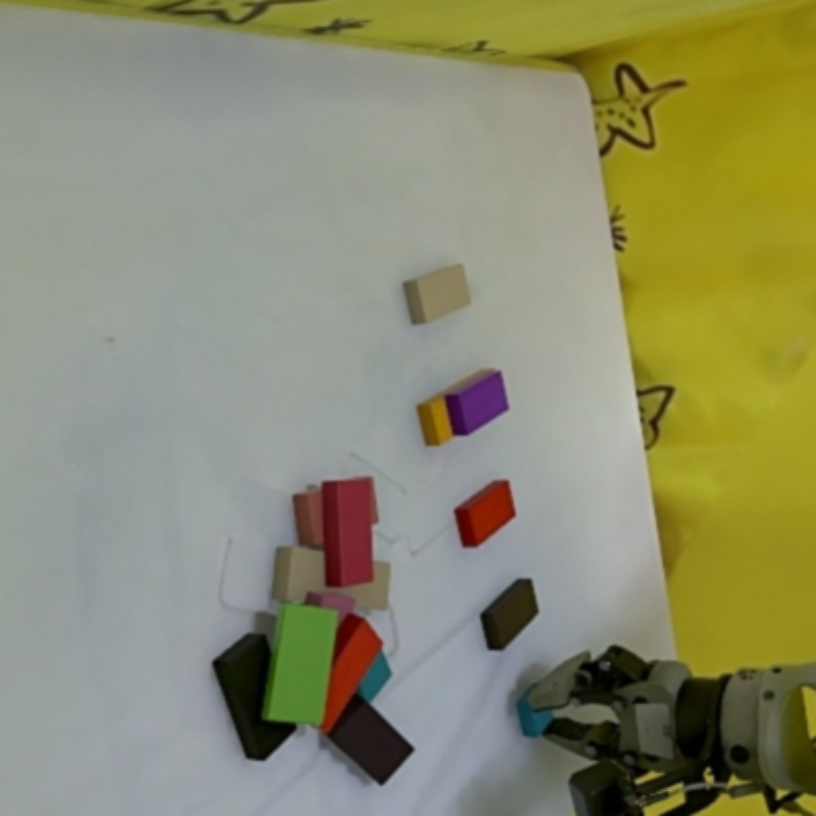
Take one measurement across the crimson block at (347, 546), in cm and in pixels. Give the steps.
True size ≈ 5.9 cm
Endpoints: (345, 480), (349, 586)
Size in pixels = √((349 - 345)² + (586 - 480)²) = 106 px
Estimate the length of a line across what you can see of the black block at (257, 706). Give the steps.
True size ≈ 6.2 cm
Endpoints: (236, 642), (273, 752)
Size in pixels = √((273 - 236)² + (752 - 642)²) = 116 px
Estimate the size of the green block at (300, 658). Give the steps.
True size ≈ 5.9 cm
Endpoints: (292, 721), (308, 605)
Size in pixels = √((308 - 292)² + (721 - 605)²) = 117 px
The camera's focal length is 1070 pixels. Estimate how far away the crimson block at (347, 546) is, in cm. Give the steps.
Distance = focal length · true size / size in pixels = 1070 · 5.9 / 106 = 59.6 cm
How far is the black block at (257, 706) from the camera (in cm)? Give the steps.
Distance = focal length · true size / size in pixels = 1070 · 6.2 / 116 = 57.2 cm
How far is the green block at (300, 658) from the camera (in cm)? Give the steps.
Distance = focal length · true size / size in pixels = 1070 · 5.9 / 117 = 54.0 cm
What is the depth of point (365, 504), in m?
0.617
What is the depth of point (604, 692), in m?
0.752
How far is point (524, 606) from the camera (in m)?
0.794
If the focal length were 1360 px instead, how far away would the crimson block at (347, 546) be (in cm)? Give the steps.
Distance = focal length · true size / size in pixels = 1360 · 5.9 / 106 = 75.7 cm
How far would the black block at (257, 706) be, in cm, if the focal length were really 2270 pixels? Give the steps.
Distance = focal length · true size / size in pixels = 2270 · 6.2 / 116 = 121.3 cm
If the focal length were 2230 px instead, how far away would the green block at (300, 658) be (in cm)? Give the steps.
Distance = focal length · true size / size in pixels = 2230 · 5.9 / 117 = 112.5 cm
